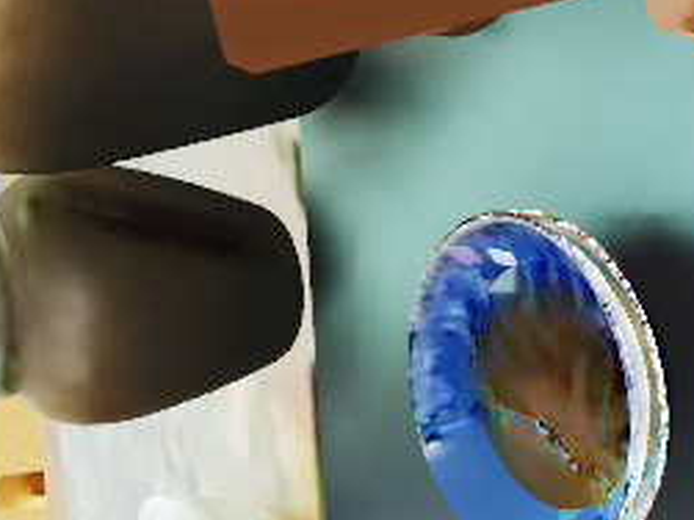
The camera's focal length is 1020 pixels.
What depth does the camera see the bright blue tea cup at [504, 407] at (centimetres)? About 25.7 cm
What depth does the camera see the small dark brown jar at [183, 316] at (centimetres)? About 34.4 cm
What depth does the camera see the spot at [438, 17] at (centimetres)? About 9.0 cm
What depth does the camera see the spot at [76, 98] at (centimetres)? About 28.0 cm
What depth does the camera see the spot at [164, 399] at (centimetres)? About 35.9 cm
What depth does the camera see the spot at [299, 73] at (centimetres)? About 32.3 cm
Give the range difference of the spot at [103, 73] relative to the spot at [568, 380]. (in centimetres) About 4.4 cm
